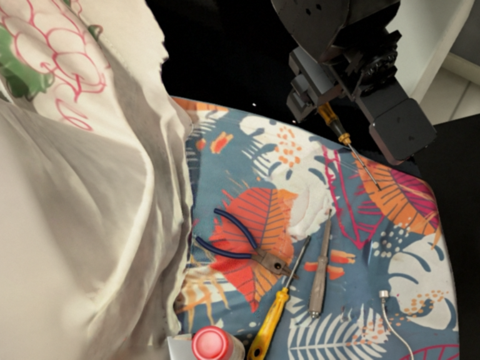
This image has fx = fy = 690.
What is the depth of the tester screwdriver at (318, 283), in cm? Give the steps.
Physical size ≈ 11.8 cm
Edge pixels: (311, 318), (331, 221)
Size in pixels = sqrt((331 - 311)^2 + (318 - 221)^2) = 99 px
Depth = focal length * physical size / size in pixels = 690 * 11.8 / 99 = 82.2 cm
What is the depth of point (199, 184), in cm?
85.9
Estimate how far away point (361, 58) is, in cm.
56.4
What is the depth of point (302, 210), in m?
0.84
